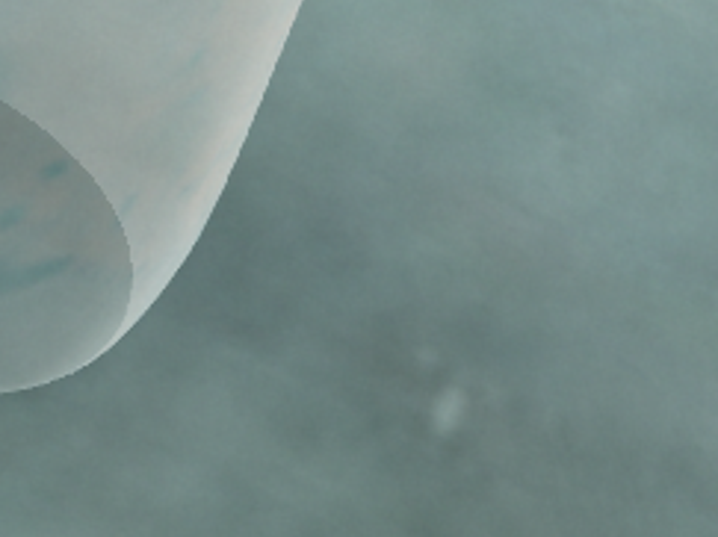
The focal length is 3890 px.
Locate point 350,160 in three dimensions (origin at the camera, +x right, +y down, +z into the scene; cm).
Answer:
(-0.1, -1.3, 46.9)

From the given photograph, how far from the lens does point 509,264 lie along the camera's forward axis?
46.5cm

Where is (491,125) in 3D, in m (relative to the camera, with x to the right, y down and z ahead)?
(0.017, -0.018, 0.485)

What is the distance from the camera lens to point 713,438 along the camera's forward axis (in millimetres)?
455

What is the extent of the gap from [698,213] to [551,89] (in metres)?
0.026

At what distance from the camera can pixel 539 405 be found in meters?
0.447

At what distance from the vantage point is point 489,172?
1.567 ft

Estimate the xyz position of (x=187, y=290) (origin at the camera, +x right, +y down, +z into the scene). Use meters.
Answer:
(-0.019, 0.002, 0.439)

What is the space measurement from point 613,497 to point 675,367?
28 millimetres

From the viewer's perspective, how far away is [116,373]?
42.3cm

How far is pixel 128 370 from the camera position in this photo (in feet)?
1.393

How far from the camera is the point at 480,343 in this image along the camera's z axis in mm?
452

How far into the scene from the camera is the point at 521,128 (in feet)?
1.599

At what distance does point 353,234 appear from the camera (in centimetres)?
45.8

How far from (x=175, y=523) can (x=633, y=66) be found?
4.92 inches
